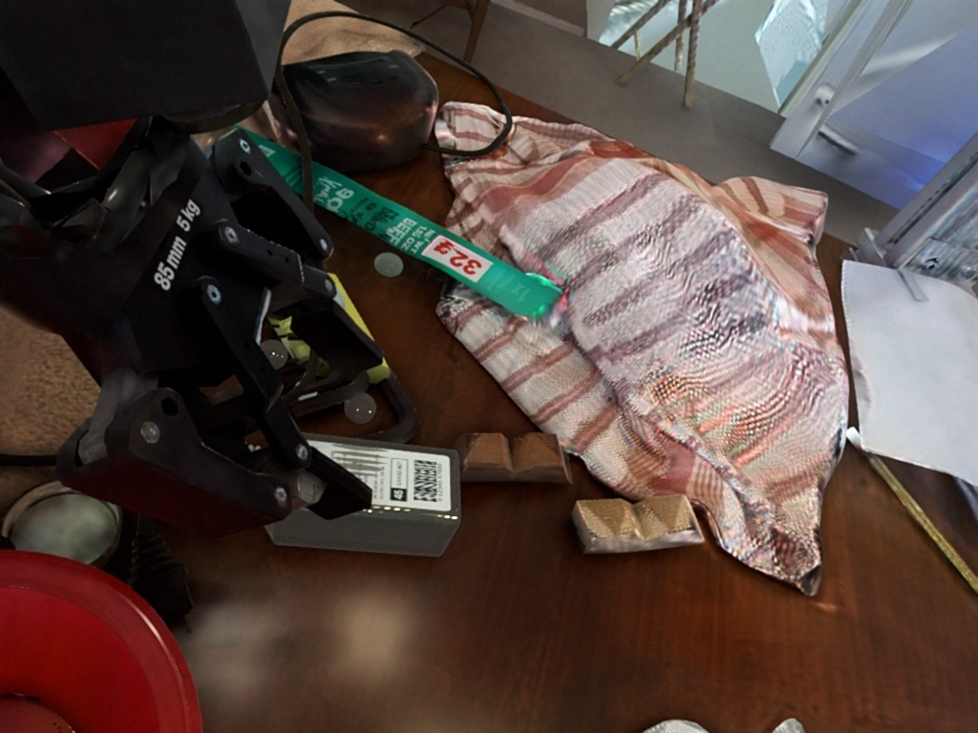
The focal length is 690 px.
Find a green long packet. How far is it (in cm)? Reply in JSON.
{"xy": [391, 217], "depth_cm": 45.7}
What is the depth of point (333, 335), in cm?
28.4
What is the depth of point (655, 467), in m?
0.412
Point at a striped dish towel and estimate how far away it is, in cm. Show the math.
Pixel: (653, 315)
Endpoints: (443, 289), (847, 402)
Size in the image = sqrt((847 - 443)^2 + (402 - 289)^2) = 420 px
Actual size: about 28.4 cm
Depth = focal length * actual size / size in the image = 690 * 28.4 / 420 = 46.7 cm
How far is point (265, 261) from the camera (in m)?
0.230
